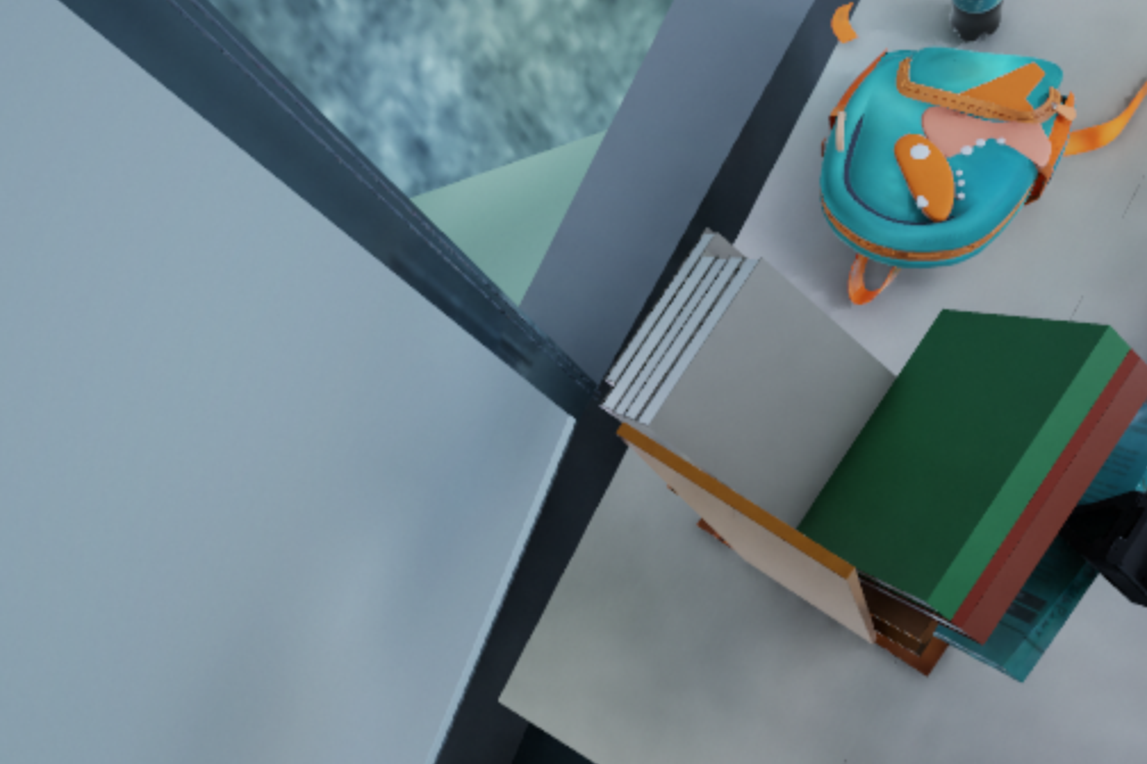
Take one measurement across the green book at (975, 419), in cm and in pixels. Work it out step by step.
True size ≈ 23.6 cm
Opposite edges: (869, 580), (1043, 318)
Apparent size = sqrt((1043 - 869)^2 + (580 - 318)^2) = 315 px
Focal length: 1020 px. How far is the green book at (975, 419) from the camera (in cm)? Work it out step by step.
Distance = focal length * true size / apparent size = 1020 * 23.6 / 315 = 76.4 cm
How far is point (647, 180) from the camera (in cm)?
176.0
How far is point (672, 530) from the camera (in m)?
1.24
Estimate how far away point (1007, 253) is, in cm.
117.8
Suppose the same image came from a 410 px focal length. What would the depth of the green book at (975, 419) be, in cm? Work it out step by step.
Distance = focal length * true size / apparent size = 410 * 23.6 / 315 = 30.7 cm
